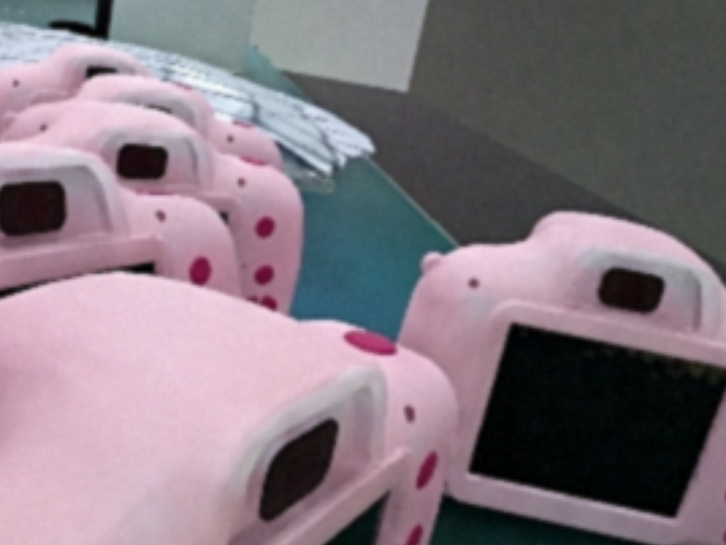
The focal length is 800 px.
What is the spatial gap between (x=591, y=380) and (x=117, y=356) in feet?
0.364

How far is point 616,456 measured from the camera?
6.45 inches

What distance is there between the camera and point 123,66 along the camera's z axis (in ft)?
0.889

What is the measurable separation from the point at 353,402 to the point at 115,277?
1.19 inches

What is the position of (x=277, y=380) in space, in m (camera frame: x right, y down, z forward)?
(-0.008, 0.009, 0.070)

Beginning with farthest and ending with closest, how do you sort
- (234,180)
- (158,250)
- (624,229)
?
1. (234,180)
2. (624,229)
3. (158,250)

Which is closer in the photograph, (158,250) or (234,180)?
(158,250)

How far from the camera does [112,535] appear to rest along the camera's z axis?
0.059 metres

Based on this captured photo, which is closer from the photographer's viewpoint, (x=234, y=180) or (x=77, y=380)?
(x=77, y=380)

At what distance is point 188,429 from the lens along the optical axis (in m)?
0.064

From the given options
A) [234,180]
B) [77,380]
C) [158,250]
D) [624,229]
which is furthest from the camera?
[234,180]

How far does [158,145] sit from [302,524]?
0.114 meters

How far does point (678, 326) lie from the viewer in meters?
0.157

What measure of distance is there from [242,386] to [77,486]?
0.050 feet

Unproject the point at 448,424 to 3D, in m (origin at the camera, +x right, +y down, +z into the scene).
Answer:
(0.011, 0.020, 0.107)

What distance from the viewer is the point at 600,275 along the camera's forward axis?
0.155m

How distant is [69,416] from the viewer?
66 millimetres

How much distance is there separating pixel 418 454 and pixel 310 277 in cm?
18.6

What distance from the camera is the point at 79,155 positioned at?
0.117 metres

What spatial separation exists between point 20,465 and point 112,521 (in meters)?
0.010

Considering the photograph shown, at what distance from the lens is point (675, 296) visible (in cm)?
15.6

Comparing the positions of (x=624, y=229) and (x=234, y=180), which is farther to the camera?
(x=234, y=180)

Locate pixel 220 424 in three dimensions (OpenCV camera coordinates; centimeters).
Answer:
(-1.2, 1.2, 6.4)
